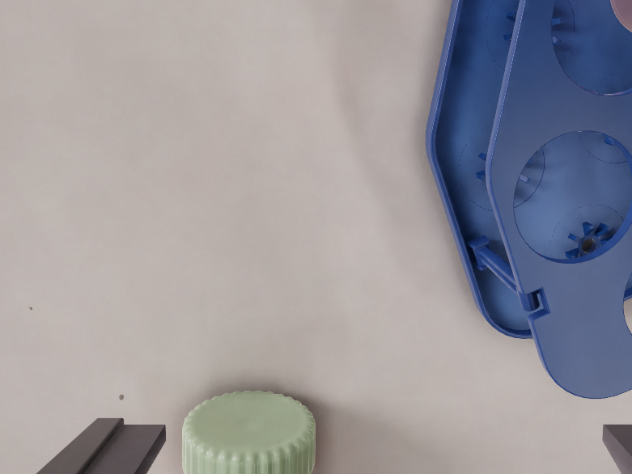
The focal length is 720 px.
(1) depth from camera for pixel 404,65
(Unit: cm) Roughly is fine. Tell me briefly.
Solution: Maybe 18 centimetres.
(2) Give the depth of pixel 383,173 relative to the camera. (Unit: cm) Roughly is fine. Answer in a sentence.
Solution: It's about 19 centimetres away.
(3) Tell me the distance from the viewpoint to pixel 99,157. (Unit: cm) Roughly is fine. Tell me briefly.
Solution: Looks like 18 centimetres.
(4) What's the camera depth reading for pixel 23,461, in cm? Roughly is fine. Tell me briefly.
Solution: Somewhere near 20 centimetres.
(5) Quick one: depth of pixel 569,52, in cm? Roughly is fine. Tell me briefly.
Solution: Approximately 19 centimetres.
